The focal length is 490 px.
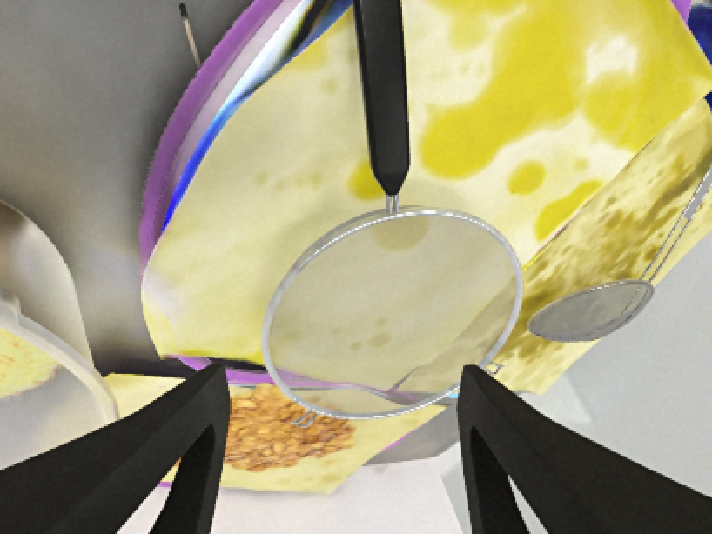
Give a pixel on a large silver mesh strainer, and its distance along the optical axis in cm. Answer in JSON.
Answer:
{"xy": [429, 312], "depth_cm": 42.3}

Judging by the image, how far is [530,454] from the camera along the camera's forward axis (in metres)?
0.067

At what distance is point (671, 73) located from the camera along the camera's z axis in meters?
0.316

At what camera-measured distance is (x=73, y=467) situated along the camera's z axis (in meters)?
0.055

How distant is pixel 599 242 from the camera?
50.1cm

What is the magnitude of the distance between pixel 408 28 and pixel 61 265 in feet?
0.903

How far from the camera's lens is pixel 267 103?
256mm

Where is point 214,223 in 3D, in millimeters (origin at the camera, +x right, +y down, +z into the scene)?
(-93, -28, 312)

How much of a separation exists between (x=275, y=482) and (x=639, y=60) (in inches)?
29.32

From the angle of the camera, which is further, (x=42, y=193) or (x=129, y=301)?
(x=129, y=301)

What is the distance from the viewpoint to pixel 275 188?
0.316m

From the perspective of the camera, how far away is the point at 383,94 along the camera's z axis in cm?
23.9

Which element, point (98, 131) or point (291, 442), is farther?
point (291, 442)

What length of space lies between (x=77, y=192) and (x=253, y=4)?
17.4 cm

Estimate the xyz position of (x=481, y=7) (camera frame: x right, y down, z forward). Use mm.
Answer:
(77, -153, 257)

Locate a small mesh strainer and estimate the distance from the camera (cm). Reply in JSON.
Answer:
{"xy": [564, 312], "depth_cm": 51.0}

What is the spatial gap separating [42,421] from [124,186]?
220 mm

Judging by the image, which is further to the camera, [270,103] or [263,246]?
[263,246]

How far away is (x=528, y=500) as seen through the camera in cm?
6.6
